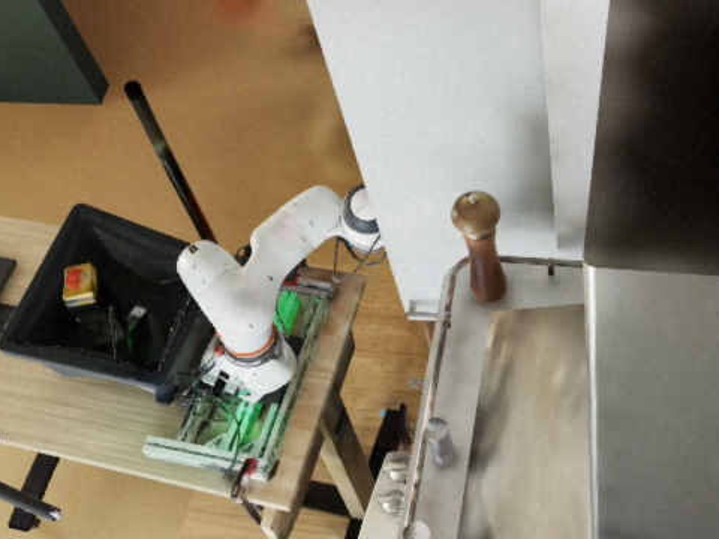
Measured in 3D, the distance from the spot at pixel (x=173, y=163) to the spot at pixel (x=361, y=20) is 1.09 m.
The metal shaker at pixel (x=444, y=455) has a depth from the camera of 1.36 m.
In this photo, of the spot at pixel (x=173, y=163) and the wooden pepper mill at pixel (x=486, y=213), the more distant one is the spot at pixel (x=173, y=163).
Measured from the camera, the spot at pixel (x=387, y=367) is 3.42 m away.
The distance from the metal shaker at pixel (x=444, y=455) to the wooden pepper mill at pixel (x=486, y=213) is 0.32 m.
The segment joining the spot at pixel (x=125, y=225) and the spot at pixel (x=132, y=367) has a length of 0.38 m.
